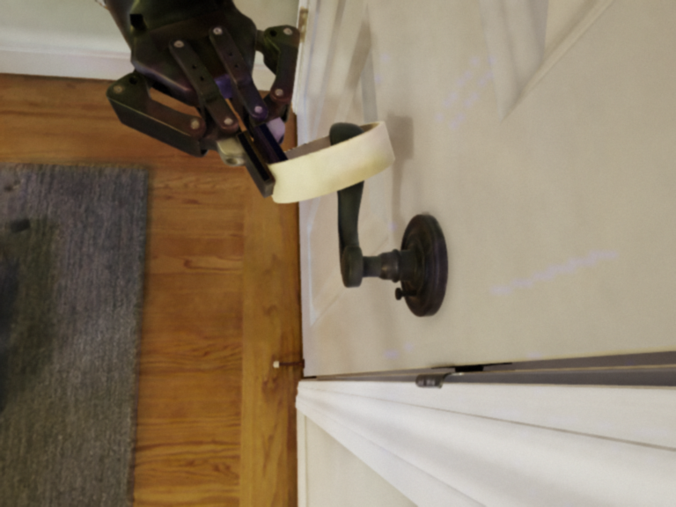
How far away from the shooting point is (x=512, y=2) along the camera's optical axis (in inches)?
7.45

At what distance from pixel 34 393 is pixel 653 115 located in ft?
4.081

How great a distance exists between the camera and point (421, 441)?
0.241 m

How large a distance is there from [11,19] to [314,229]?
0.951m

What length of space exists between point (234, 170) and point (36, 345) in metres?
0.675

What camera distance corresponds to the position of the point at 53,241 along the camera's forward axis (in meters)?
1.095

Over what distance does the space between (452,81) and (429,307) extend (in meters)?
0.128

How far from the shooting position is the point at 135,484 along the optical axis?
97.8cm

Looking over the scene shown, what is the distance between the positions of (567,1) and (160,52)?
22.1 cm

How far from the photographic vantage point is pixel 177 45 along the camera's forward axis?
9.99 inches

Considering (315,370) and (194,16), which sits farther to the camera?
(315,370)

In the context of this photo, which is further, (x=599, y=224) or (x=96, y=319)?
(x=96, y=319)

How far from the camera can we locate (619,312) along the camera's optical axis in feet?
0.405

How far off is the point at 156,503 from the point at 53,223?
2.464 feet

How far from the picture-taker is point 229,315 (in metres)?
1.124

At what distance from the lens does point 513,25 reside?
7.36 inches

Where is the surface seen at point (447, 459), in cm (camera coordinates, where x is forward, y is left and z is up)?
(20.3, -5.3, -10.0)

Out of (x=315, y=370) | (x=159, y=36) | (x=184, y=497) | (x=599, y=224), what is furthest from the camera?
(x=184, y=497)

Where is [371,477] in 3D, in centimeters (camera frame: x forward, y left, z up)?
(38.6, -3.1, -20.6)

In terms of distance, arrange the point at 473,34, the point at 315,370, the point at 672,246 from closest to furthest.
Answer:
the point at 672,246
the point at 473,34
the point at 315,370

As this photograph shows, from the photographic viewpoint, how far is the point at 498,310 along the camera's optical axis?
186 millimetres

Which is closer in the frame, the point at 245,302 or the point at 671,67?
the point at 671,67

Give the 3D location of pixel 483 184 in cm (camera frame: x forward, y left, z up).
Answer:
(19.9, -6.9, 3.3)
